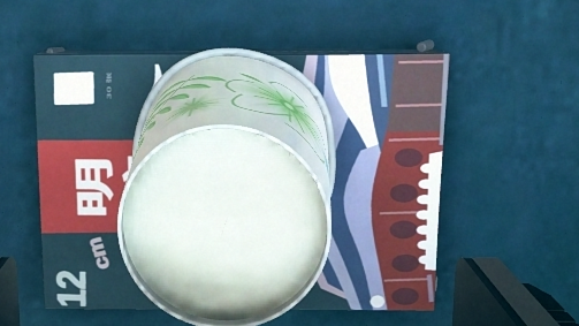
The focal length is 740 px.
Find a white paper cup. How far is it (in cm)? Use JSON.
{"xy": [205, 168], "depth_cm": 18.2}
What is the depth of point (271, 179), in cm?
18.2
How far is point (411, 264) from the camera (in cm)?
26.9
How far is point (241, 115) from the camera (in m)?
0.186
